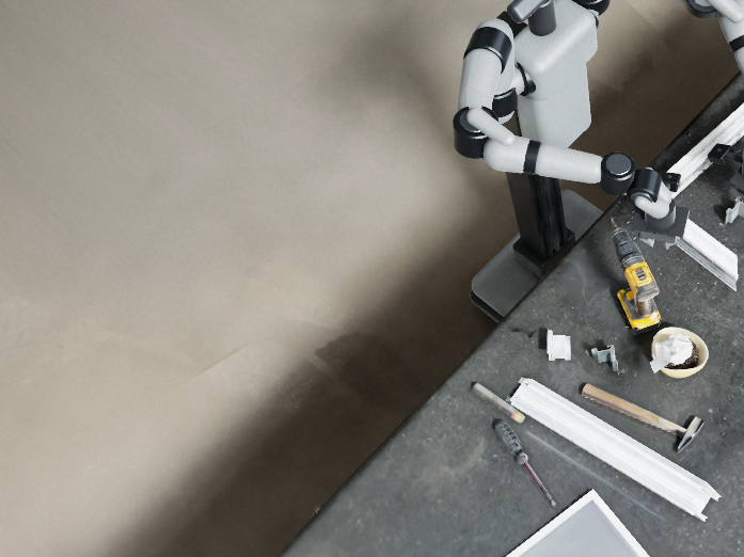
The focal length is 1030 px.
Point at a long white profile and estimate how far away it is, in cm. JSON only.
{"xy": [578, 429], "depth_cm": 224.3}
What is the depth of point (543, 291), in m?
2.429
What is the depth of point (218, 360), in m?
3.585
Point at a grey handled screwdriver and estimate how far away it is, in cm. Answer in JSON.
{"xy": [510, 438], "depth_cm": 224.8}
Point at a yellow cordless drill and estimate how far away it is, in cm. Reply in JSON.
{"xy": [635, 302], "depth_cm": 225.8}
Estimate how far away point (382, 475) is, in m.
2.313
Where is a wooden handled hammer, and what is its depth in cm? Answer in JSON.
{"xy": [618, 404], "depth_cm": 224.5}
